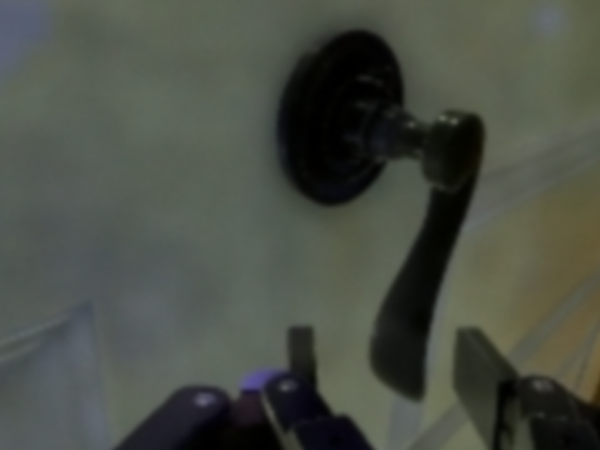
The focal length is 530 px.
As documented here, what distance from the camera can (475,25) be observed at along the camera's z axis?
245 millimetres

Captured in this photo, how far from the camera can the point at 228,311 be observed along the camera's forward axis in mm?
190

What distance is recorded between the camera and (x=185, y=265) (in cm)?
16.9

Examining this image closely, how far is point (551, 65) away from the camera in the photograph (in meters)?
0.324

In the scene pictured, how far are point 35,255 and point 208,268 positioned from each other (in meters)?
0.056

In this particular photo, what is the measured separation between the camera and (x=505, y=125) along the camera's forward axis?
0.305 metres

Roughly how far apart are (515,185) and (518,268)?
0.273 ft

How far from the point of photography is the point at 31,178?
127 millimetres

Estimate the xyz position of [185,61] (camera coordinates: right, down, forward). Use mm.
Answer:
(-30, -44, 145)

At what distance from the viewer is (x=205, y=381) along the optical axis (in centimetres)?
19.4

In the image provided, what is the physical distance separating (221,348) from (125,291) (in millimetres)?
51

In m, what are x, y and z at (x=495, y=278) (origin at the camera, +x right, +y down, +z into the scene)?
(0.146, 0.040, 0.382)

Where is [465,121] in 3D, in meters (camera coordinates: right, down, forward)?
(0.051, -0.031, 0.158)

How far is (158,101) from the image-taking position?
0.472ft

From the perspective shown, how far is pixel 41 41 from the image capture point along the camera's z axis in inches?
4.70
